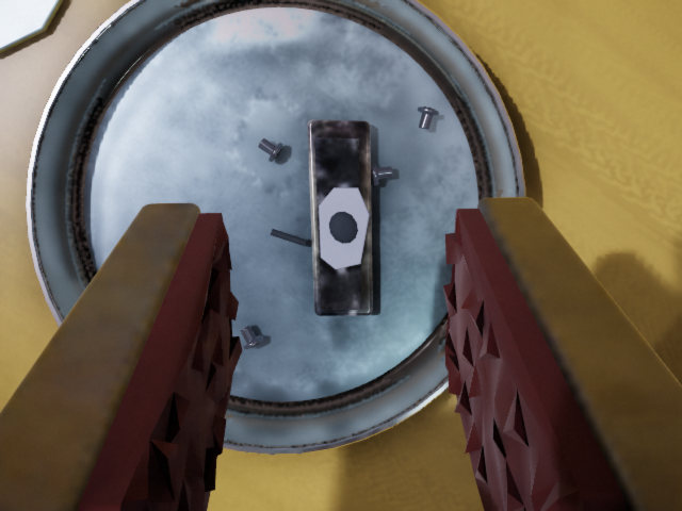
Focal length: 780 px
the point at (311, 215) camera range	5.9 inches
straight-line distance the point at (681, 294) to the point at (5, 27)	5.6 inches
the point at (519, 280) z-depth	2.2 inches
